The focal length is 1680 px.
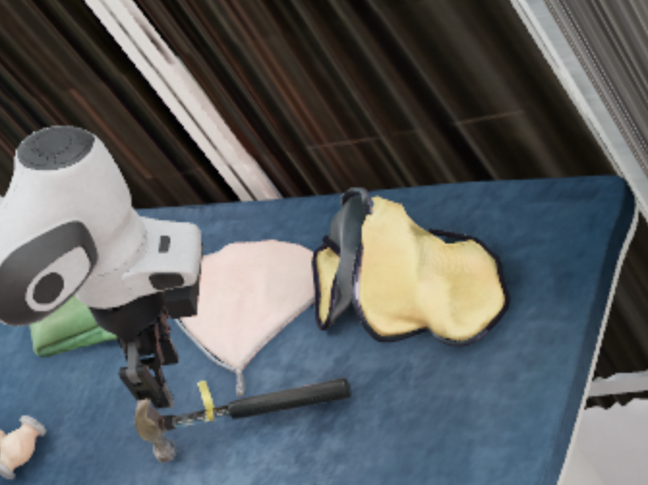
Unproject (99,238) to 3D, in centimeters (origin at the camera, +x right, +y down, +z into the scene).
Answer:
(-20.2, -0.3, 150.7)

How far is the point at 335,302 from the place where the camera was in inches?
70.60

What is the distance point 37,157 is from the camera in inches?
57.64

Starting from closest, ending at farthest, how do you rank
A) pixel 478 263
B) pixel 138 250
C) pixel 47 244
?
1. pixel 47 244
2. pixel 138 250
3. pixel 478 263

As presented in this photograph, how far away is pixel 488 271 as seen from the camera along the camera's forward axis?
1734 millimetres

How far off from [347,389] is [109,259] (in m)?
0.317

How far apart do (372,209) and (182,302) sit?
0.286 meters

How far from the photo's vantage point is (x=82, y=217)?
4.865 feet

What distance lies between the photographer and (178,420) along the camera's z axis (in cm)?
176.2

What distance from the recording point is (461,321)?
1696 mm

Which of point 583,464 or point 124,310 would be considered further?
point 583,464

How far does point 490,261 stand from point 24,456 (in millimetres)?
581

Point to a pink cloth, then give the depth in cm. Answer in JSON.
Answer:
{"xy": [273, 283], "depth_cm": 186.9}

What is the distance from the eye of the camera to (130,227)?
5.048 ft

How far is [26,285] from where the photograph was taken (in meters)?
1.447

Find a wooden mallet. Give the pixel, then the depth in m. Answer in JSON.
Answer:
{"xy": [18, 451], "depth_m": 1.888}

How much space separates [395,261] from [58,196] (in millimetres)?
429

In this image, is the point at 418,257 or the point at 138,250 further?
the point at 418,257

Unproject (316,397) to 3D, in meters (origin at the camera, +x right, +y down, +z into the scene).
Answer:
(-0.008, 0.159, 1.723)
